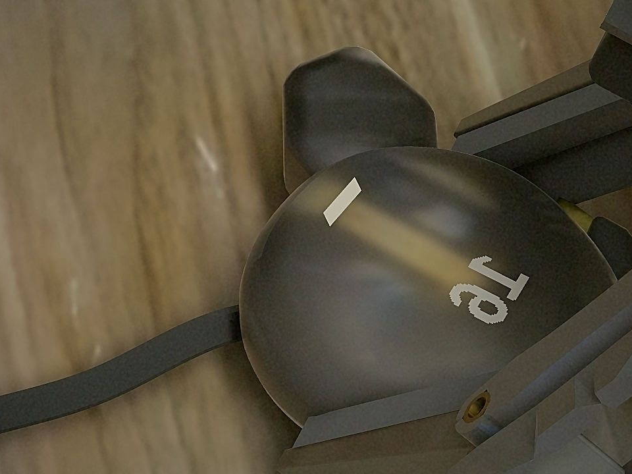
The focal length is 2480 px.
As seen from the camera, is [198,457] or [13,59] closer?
[198,457]

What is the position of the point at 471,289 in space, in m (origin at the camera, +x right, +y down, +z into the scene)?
(0.028, 0.010, 0.449)

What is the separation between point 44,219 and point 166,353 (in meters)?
0.051

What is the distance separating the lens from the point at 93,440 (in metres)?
0.481

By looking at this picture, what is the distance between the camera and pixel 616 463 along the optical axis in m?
0.395

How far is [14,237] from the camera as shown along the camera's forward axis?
50.3cm

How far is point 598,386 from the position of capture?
1.185 ft

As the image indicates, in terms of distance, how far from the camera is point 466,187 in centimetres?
45.9

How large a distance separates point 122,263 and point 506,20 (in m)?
0.100

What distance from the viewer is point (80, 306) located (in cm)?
49.5

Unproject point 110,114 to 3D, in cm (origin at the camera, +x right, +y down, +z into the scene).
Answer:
(-4.3, -2.6, 51.8)

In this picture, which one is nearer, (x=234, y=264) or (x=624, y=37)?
(x=624, y=37)

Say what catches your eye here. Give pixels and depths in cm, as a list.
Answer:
- black tape measure (413, 243): 45.4 cm

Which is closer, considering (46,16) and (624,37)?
(624,37)

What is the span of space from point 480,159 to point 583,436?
0.086 meters

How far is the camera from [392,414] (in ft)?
1.397

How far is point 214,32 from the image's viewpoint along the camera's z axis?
1.733 ft
